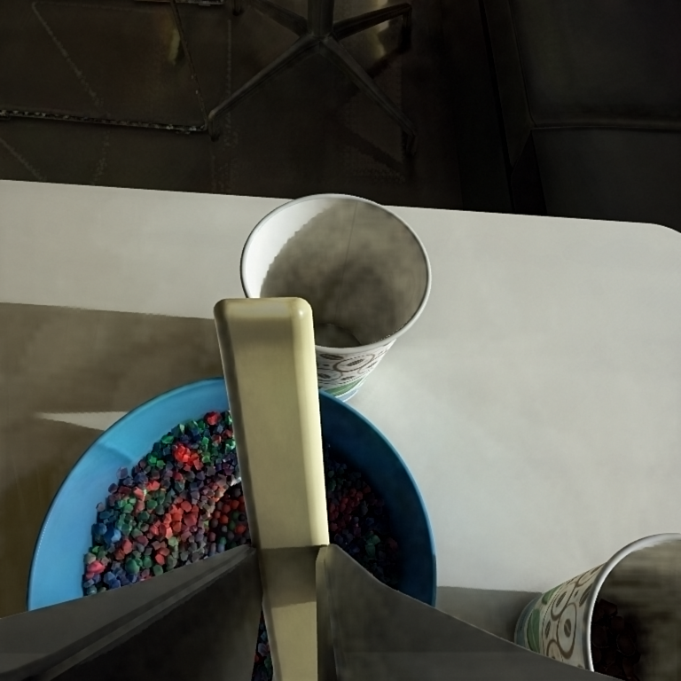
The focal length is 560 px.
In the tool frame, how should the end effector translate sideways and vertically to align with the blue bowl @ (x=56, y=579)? 11.6 centimeters to the left and 13.3 centimeters down
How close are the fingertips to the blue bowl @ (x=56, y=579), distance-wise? Approximately 20.5 centimeters
